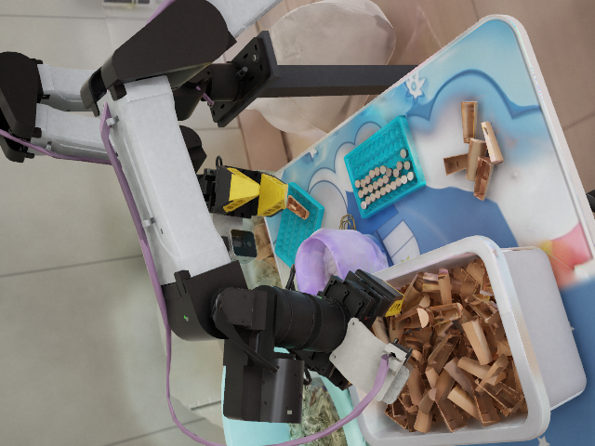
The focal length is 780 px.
Along the camera's viewing axis, the casing at x=461, y=164 is 0.92 m out.
The z-distance from the camera to pixel x=195, y=98 is 1.22 m.
Between pixel x=188, y=255 and the teal tray at x=393, y=142, the more distant from the lens is the teal tray at x=393, y=142.
